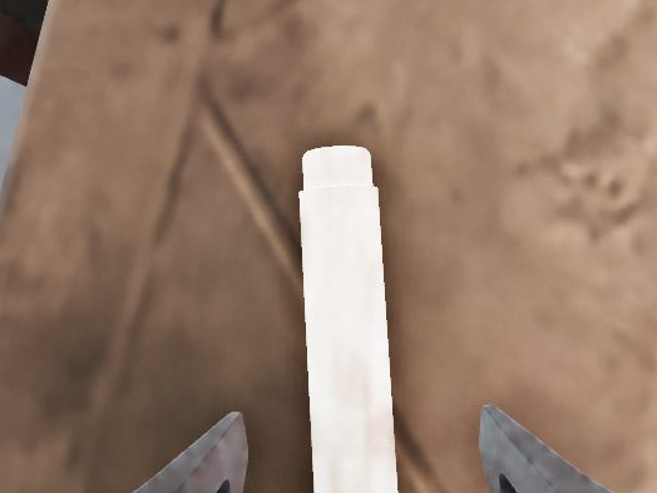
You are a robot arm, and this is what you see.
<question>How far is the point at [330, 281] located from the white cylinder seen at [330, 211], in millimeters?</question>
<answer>18mm</answer>
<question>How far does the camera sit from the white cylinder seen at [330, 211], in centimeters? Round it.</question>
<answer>It's about 11cm away.</answer>
